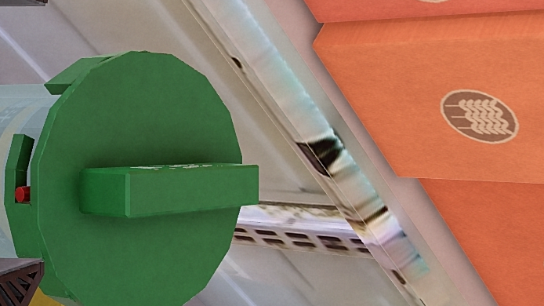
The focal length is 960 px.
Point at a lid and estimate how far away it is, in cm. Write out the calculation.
Location: (139, 143)
Endpoints: (53, 299), (196, 70)
Size in pixels = √((196 − 53)² + (299 − 70)²) = 270 px
Physical size ≈ 9.1 cm
Distance = focal length × physical size ÷ size in pixels = 960 × 9.1 ÷ 270 = 32.4 cm
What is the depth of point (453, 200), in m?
0.675
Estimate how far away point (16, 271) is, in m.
0.177
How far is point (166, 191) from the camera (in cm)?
29.9
